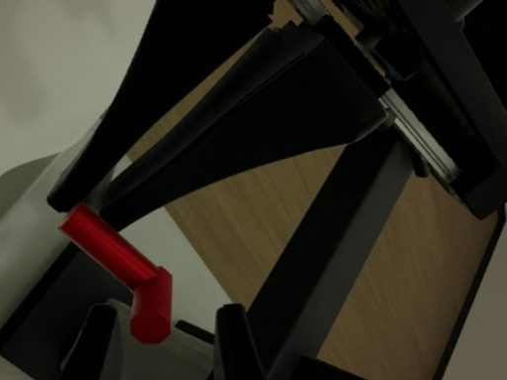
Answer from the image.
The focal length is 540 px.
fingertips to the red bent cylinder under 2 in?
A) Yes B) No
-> A) Yes
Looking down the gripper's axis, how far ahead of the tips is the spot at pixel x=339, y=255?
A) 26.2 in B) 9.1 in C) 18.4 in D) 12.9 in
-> B) 9.1 in
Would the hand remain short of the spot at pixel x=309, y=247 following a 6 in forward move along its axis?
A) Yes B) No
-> A) Yes
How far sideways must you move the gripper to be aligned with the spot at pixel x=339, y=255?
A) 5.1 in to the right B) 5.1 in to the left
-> A) 5.1 in to the right
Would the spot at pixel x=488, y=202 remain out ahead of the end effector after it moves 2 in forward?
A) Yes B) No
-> B) No
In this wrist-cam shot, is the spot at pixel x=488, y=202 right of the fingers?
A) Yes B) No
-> A) Yes
